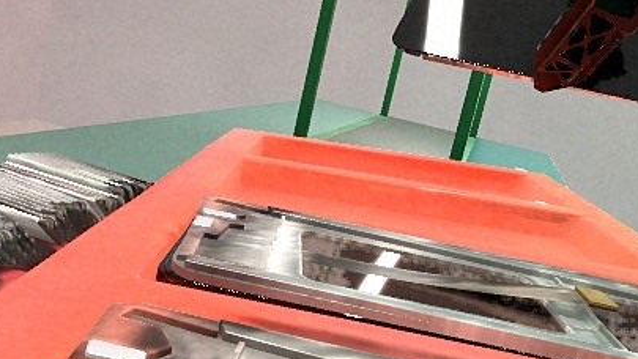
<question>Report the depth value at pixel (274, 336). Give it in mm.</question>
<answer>139</answer>
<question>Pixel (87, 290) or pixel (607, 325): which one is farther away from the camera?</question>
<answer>pixel (607, 325)</answer>
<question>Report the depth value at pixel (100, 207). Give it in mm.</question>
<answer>841</answer>
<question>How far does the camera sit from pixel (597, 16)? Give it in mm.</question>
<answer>357</answer>
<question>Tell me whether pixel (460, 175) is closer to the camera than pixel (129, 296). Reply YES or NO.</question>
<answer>NO</answer>
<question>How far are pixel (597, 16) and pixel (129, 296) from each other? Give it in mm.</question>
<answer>284</answer>
